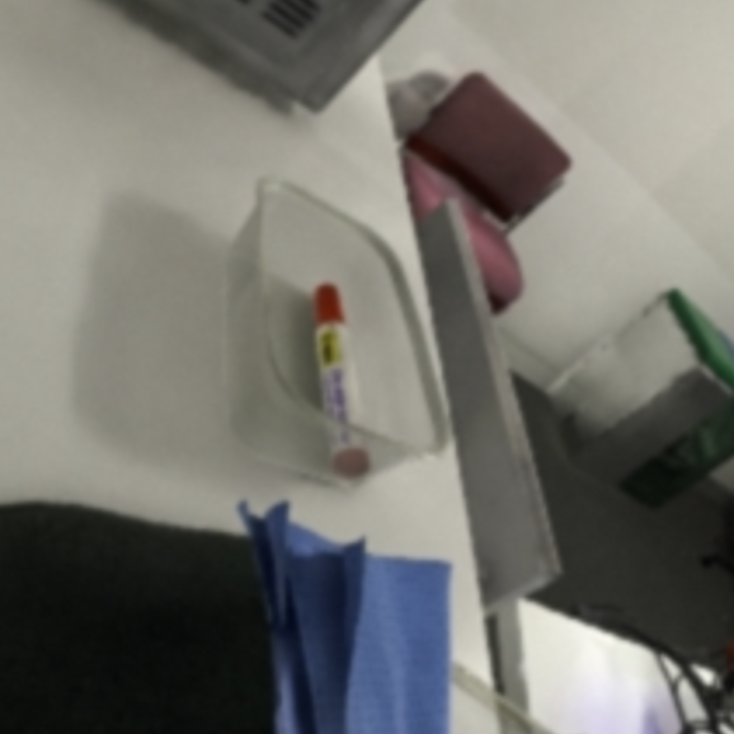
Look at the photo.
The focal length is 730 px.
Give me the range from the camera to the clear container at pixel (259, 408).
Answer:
Approximately 32.0cm.
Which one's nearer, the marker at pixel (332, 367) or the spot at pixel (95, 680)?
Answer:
Closer: the spot at pixel (95, 680)
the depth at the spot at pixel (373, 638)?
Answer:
It's roughly 20.1cm from the lens.
